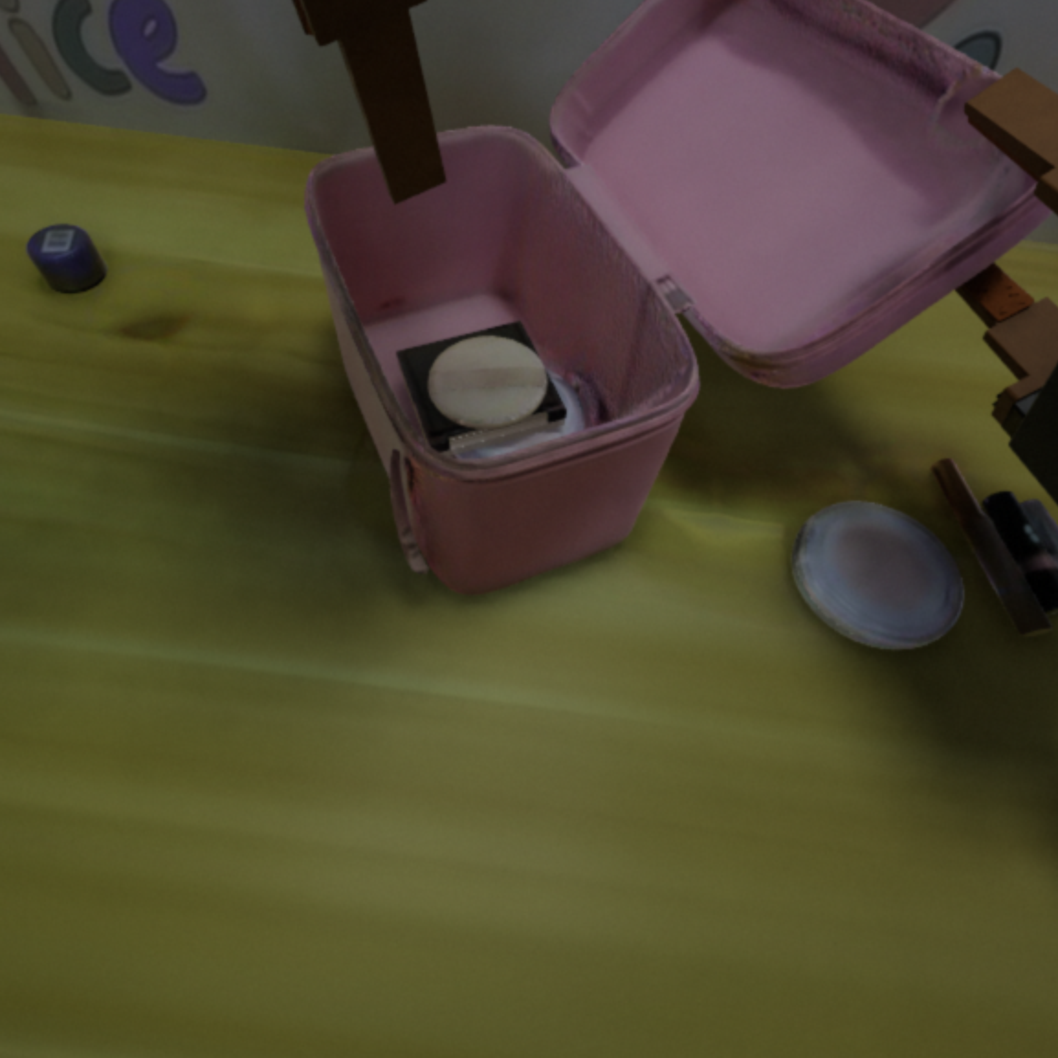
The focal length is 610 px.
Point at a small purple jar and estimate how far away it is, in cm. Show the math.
Position in the image: (68, 274)
Opposite edges: (42, 275), (93, 241)
Apparent size = √((93 - 42)² + (275 - 241)²) = 61 px
Physical size ≈ 3.4 cm
Depth = focal length × physical size / apparent size = 610 × 3.4 / 61 = 34.0 cm
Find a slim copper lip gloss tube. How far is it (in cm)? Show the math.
Position in the image: (1018, 593)
Opposite edges: (937, 461), (1038, 634)
Apparent size = √((1038 - 937)² + (634 - 461)²) = 200 px
Physical size ≈ 9.5 cm
Depth = focal length × physical size / apparent size = 610 × 9.5 / 200 = 29.0 cm
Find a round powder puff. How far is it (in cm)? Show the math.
Position in the image: (483, 365)
Opposite edges: (427, 382), (547, 382)
Apparent size = 547 - 427 = 120 px
Physical size ≈ 5.7 cm
Depth = focal length × physical size / apparent size = 610 × 5.7 / 120 = 29.0 cm
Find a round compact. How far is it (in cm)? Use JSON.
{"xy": [886, 580], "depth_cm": 27.7}
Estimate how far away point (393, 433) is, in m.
0.225
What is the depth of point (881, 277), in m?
0.235
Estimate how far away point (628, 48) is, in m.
0.295
